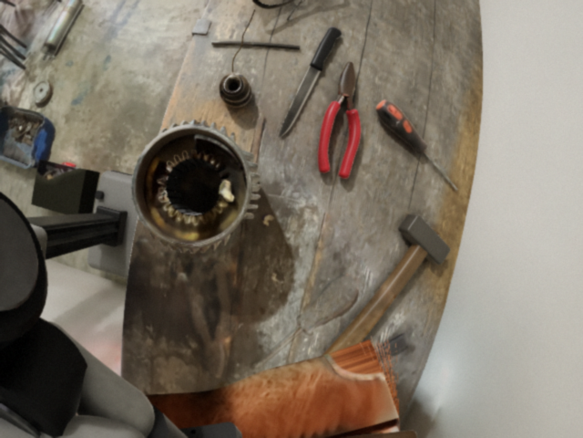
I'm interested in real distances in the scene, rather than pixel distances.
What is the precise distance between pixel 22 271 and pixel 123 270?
4.356 ft

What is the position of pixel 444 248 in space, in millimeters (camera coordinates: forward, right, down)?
(450, 257, 50)

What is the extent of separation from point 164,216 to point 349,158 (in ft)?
0.88

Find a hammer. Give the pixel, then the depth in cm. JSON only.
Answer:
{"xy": [427, 236], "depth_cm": 44.4}

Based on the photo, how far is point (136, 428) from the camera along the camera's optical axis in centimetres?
10.8

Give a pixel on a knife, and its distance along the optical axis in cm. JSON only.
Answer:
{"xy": [317, 58], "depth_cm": 41.5}

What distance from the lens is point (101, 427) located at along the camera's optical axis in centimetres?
9.3

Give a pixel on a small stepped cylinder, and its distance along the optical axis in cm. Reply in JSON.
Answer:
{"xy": [232, 89], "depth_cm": 38.7}

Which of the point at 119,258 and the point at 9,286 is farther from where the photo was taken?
the point at 119,258

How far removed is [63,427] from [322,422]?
0.663 feet

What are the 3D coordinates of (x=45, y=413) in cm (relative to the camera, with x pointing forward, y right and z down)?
(7.1, -9.8, 7.8)

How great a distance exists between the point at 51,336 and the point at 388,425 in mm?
285

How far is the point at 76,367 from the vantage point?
104 mm

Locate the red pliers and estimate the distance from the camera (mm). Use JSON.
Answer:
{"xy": [347, 76], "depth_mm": 417}

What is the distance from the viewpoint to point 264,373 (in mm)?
271

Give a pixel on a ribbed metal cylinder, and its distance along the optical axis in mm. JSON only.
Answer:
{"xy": [180, 155], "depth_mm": 318}

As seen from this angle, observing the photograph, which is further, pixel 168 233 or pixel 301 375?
pixel 168 233

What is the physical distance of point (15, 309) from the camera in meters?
0.07

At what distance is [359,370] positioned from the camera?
0.819ft

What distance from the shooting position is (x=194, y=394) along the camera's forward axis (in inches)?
10.34

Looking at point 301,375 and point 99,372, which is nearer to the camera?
point 99,372

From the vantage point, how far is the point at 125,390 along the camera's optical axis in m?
0.12
